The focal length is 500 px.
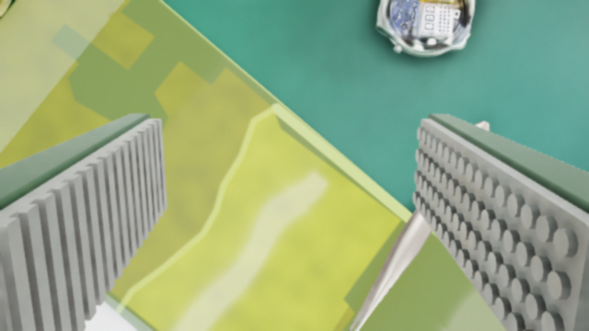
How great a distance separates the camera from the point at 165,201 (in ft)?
0.39

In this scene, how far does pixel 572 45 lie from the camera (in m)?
0.26

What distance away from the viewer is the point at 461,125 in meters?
0.10

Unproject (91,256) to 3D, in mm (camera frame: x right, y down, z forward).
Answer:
(-30, 14, 75)

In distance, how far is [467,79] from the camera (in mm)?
257

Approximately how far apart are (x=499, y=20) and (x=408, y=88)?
59 millimetres

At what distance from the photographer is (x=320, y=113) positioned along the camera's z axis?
0.834ft

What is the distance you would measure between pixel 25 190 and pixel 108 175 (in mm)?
20

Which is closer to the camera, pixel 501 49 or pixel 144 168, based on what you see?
pixel 144 168

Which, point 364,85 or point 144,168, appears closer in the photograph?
point 144,168

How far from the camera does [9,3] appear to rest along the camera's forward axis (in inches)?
9.76

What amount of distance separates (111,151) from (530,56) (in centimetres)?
23.7

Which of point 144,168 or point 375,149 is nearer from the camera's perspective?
point 144,168

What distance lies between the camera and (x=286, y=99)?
0.25 meters

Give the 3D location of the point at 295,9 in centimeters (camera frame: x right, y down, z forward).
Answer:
(0.1, -8.0, 25.5)

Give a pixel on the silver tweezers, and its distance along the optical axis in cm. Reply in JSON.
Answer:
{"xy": [386, 279], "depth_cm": 23.7}

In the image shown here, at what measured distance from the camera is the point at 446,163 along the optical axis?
9.7cm
